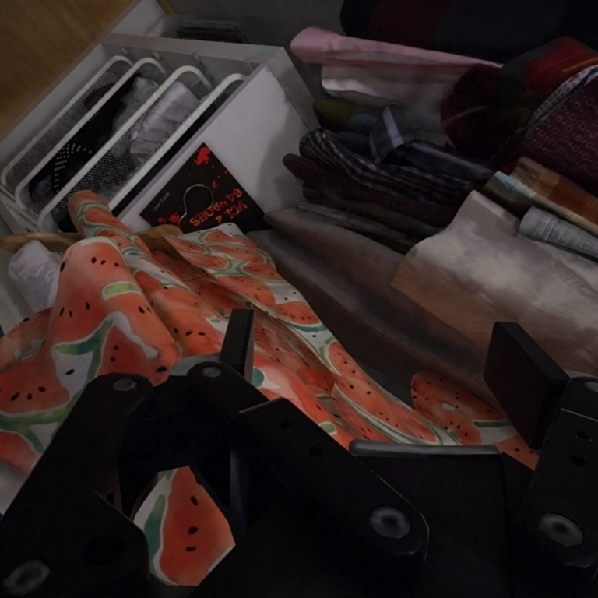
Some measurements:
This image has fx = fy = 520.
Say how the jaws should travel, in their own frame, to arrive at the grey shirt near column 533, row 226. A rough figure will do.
17 centimeters to the right, 3 centimeters down, 25 centimeters forward
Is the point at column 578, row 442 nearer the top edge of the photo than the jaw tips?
no
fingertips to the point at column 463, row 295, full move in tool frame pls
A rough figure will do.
13 centimeters to the right, 9 centimeters down, 26 centimeters forward
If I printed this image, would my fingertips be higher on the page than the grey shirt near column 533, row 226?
no
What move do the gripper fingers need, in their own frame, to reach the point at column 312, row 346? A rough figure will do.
0 centimeters to the left, 17 centimeters down, 31 centimeters forward
